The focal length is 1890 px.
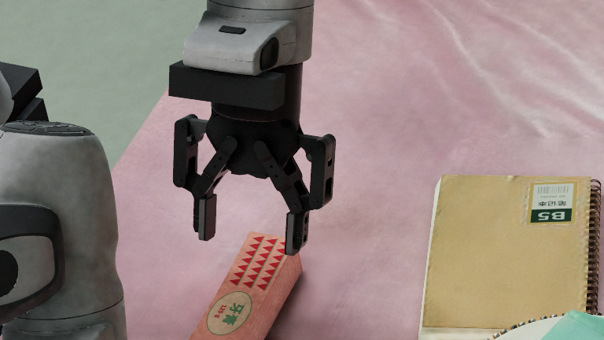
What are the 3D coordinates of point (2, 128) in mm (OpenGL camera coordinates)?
(-208, 29, -1310)

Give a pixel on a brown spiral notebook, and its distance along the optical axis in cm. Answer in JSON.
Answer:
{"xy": [490, 247], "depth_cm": 164.9}

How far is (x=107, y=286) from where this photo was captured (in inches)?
52.53

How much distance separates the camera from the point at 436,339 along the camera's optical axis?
5.199ft

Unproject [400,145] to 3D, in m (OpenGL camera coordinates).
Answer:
(0.094, 0.023, -1.794)

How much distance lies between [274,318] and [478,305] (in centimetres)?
17.6

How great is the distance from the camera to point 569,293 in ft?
5.23

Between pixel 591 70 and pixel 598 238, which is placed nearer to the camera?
pixel 598 238

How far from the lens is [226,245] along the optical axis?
1.71 meters

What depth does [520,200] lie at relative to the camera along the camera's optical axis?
1692 millimetres

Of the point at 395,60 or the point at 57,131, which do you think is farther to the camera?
the point at 395,60

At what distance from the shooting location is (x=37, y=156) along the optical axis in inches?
50.71

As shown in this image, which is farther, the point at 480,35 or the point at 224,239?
the point at 480,35

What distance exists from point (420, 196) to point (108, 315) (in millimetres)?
476

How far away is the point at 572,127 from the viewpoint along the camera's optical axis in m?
1.78

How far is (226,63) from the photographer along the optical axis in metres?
1.48

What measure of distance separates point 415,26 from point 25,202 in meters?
0.75

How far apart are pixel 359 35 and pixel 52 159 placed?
2.302 feet
